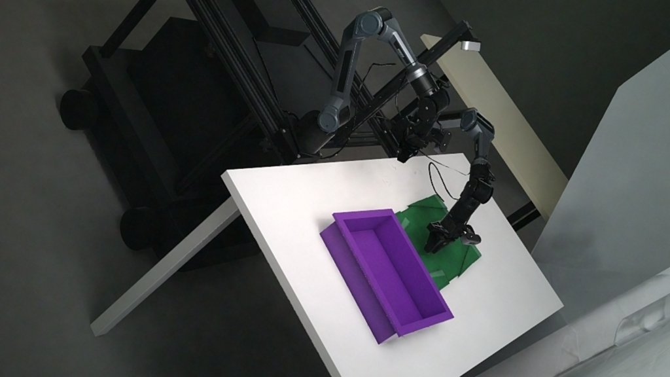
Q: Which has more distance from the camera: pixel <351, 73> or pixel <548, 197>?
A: pixel <548, 197>
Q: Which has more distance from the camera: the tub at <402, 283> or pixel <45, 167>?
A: pixel <45, 167>
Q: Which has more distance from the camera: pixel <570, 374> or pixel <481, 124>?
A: pixel <570, 374>
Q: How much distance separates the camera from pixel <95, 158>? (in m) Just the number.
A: 2.61
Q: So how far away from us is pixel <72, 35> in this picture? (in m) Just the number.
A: 2.92
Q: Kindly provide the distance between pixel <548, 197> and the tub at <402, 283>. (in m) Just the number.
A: 1.63
